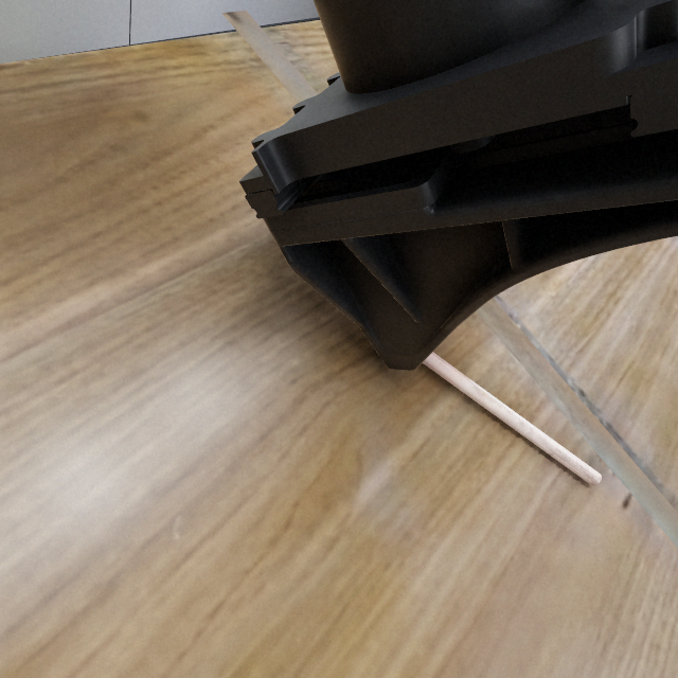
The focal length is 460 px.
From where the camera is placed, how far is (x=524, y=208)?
0.087 m

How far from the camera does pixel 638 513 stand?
0.677ft

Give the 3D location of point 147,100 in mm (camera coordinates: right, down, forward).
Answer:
(-80, -100, 191)

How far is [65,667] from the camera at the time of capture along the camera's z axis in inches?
4.26

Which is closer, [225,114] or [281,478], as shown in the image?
[281,478]

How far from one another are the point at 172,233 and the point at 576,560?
0.662 feet

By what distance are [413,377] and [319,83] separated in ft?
0.552

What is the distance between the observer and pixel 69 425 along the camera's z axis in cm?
13.0

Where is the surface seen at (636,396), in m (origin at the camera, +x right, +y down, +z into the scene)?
(0.157, 0.031, 0.242)

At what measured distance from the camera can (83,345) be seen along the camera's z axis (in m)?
0.140

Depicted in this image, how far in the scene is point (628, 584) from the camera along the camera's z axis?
18.7 centimetres

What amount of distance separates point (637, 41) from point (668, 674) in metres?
0.221

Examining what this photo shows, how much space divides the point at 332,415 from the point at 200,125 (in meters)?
0.137

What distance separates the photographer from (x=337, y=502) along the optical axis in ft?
0.499

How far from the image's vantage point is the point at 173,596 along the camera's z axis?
12.3 centimetres

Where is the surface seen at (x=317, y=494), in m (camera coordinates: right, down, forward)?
(-0.007, 0.051, 0.150)

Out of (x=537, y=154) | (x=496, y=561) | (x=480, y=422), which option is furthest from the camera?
(x=480, y=422)

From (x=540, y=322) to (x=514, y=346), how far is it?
0.028 m

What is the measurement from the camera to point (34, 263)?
5.70 inches

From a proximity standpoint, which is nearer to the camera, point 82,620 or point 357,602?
point 82,620

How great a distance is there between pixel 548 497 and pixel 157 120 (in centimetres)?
22.5

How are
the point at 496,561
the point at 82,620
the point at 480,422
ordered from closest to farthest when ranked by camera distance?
the point at 82,620 → the point at 496,561 → the point at 480,422
